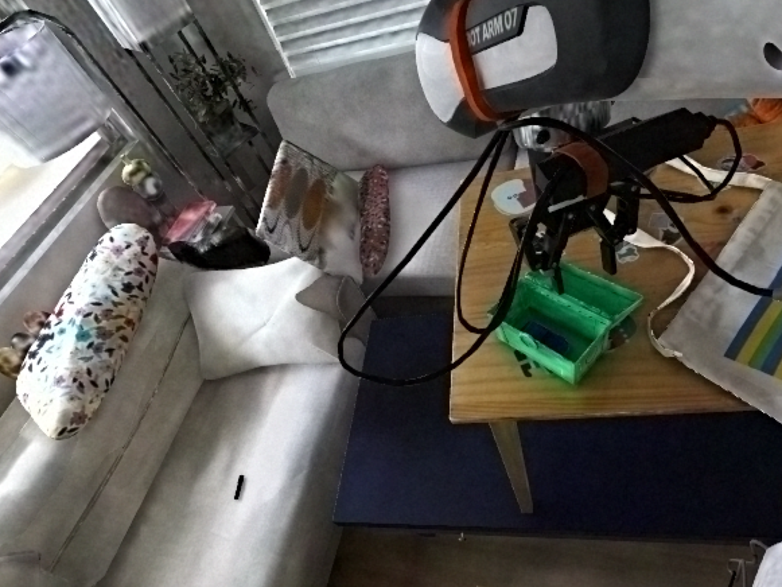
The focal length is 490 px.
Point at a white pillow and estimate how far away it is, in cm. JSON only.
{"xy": [251, 299], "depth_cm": 156.1}
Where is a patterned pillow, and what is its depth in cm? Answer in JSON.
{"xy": [45, 389], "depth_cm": 132.7}
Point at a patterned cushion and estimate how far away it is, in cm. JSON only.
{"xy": [294, 208], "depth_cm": 151.5}
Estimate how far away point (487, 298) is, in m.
0.743
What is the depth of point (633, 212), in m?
0.526
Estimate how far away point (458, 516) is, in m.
1.084
